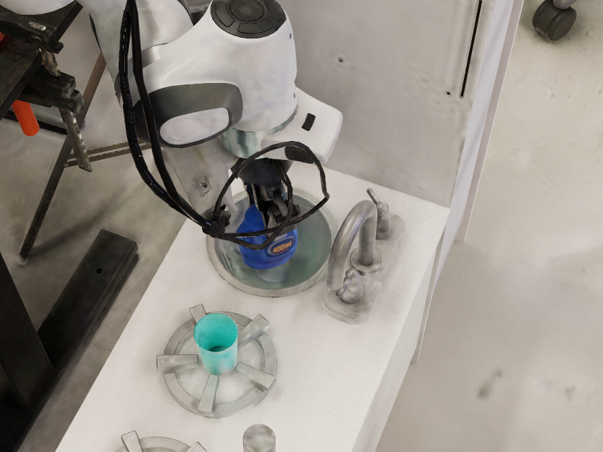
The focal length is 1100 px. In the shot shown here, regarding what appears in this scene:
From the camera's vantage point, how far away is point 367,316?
4.223ft

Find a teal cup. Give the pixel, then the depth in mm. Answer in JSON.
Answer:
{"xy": [223, 328], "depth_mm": 1227}

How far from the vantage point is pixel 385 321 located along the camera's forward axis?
1.29 m

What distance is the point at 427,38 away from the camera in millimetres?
1157

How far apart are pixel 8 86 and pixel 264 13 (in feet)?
1.02

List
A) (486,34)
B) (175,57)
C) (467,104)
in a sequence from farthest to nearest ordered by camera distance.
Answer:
(467,104) > (486,34) > (175,57)

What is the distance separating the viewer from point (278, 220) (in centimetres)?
120.0

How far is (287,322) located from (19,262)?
72.5 cm

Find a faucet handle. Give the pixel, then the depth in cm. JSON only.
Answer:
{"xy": [350, 293], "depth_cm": 127.1}

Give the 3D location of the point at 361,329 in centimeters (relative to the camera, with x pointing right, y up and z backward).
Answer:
(7.1, -12.2, -128.7)

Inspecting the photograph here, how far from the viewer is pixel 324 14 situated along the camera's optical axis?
118.8 cm

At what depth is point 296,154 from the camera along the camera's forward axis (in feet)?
3.70

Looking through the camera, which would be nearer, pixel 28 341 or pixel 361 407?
pixel 361 407

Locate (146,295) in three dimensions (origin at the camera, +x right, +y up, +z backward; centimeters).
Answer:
(-18.6, -8.3, -131.1)

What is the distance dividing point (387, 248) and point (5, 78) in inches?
19.19

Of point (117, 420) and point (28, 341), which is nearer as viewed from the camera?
point (117, 420)

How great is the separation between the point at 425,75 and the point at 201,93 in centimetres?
29.5

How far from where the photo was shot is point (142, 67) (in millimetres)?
989

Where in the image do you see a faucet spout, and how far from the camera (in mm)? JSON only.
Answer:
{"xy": [356, 218], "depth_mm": 1174}

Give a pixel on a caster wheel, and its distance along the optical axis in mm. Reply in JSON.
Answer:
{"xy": [553, 24], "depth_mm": 2100}

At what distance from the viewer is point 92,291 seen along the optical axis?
1.79 metres
